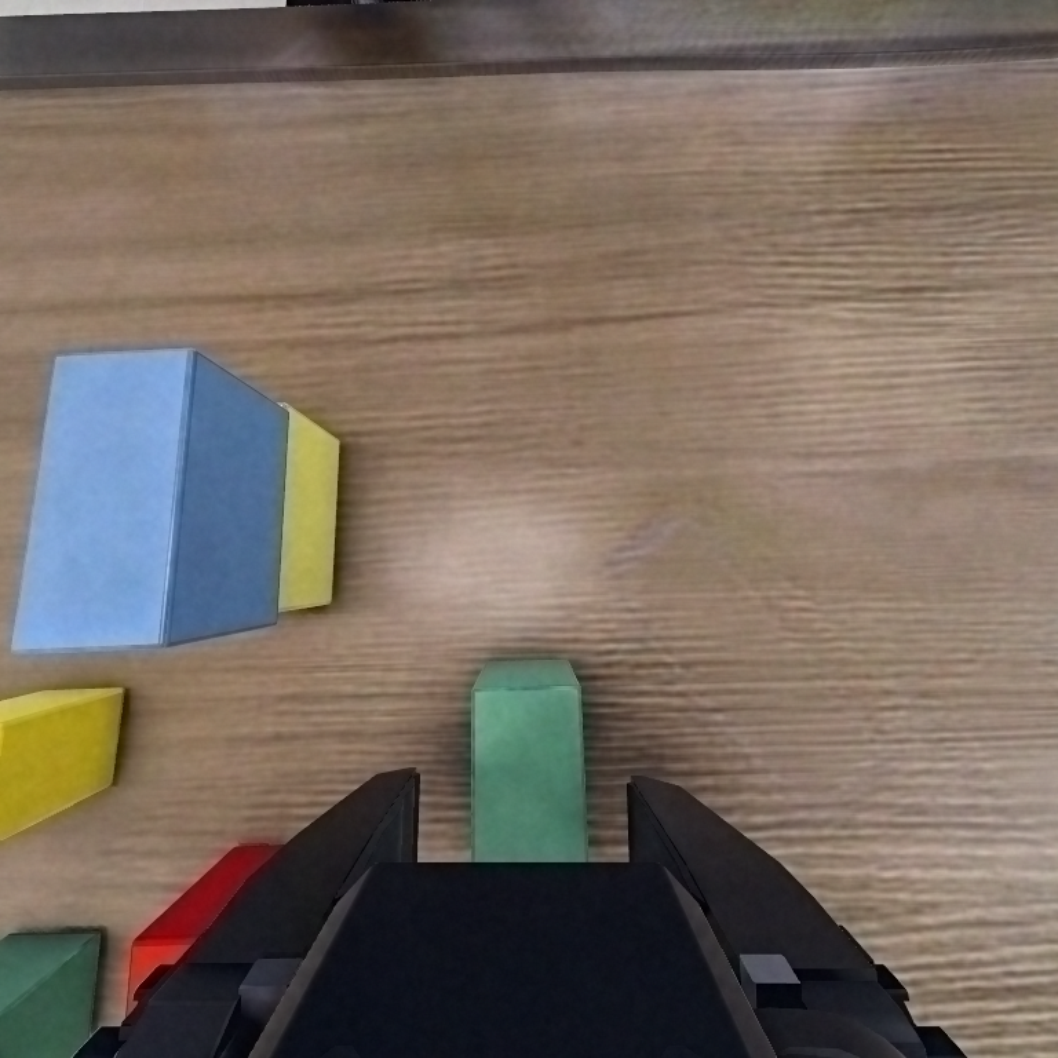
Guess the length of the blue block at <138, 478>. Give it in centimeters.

About 5.9 centimeters

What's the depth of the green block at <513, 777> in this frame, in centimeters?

About 8.5 centimeters

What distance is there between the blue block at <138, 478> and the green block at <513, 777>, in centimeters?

About 10.4 centimeters

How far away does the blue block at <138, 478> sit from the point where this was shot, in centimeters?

About 6.6 centimeters

